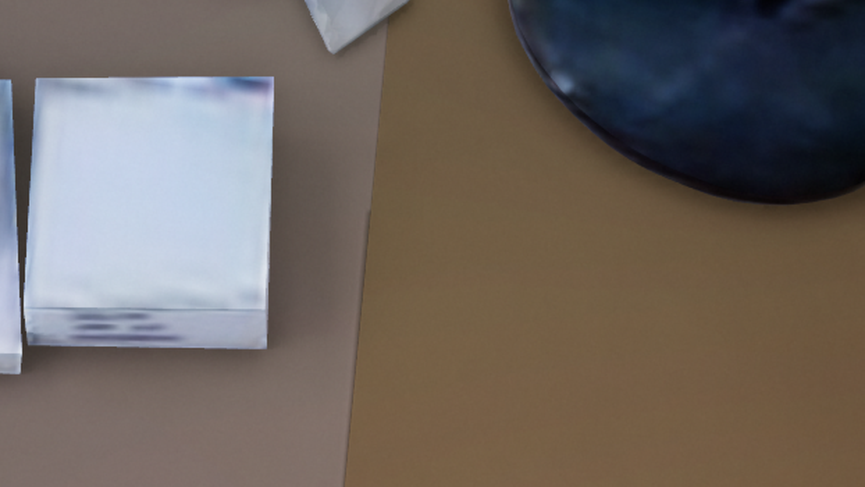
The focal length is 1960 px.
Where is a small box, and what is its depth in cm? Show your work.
Pixel: (159, 248)
Edge pixels: (144, 346), (152, 78)
Size in pixels = sqrt((152 - 144)^2 + (346 - 78)^2) = 268 px
Actual size: about 10.4 cm
Depth = focal length * actual size / size in pixels = 1960 * 10.4 / 268 = 76.1 cm
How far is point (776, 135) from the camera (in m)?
0.80
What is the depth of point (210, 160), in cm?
74.6
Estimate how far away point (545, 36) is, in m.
0.81
